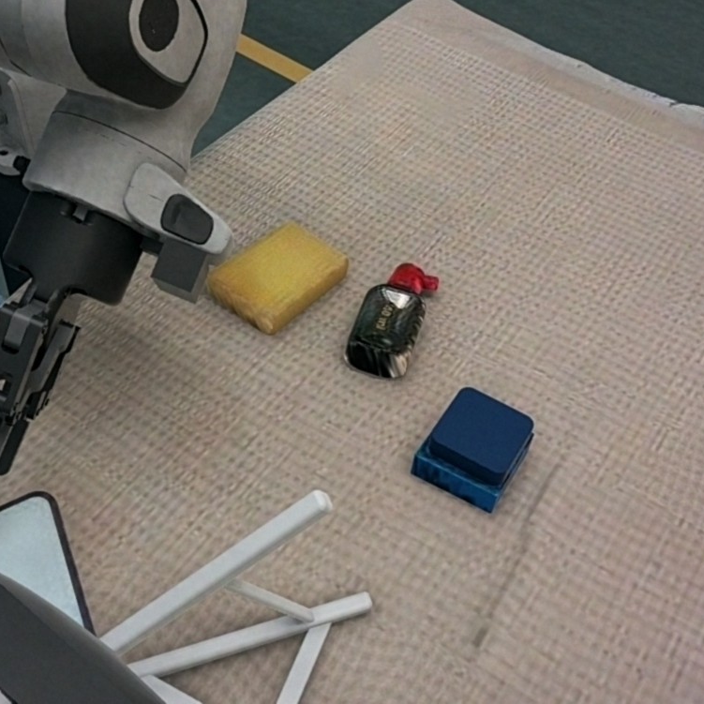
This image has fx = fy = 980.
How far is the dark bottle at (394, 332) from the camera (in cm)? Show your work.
Physical span ≈ 5.1 cm
Opposite edges: (355, 319), (417, 340)
Span in pixels = √((417 - 355)² + (340 - 319)²) = 65 px
Distance from the camera = focal length × physical span / span in pixels = 980 × 5.1 / 65 = 76.9 cm
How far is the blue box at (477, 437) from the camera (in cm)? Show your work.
Physical span ≈ 7.6 cm
Opposite edges: (450, 493), (497, 400)
Span in pixels = √((497 - 450)² + (493 - 400)²) = 104 px
Distance from the camera = focal length × physical span / span in pixels = 980 × 7.6 / 104 = 71.6 cm
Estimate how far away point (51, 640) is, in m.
0.141
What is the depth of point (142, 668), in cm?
58.9
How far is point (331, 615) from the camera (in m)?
0.624
